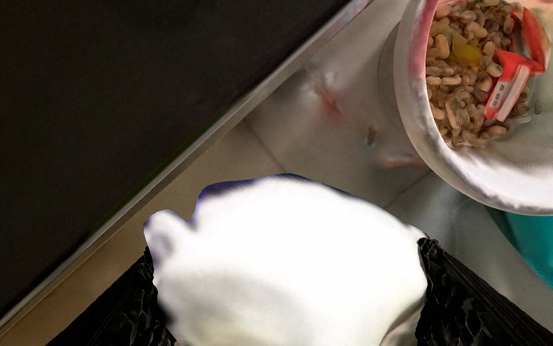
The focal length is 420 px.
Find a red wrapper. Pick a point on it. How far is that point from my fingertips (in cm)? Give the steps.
Where the fingertips would meet: pixel (294, 260), depth ≈ 9.8 cm
Red wrapper: pixel (507, 81), depth ≈ 47.8 cm
Forward = object depth − fingertip depth = 47.8 − 9.8 = 38.0 cm
Right of the fingertips ≈ 26.1 cm
Down from the fingertips ≈ -12.5 cm
Total distance = √(forward² + right² + down²) = √(38.0² + 26.1² + (-12.5)²) = 47.8 cm
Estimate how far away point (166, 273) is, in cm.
7.9
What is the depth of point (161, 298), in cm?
8.1
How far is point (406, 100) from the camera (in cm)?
34.6
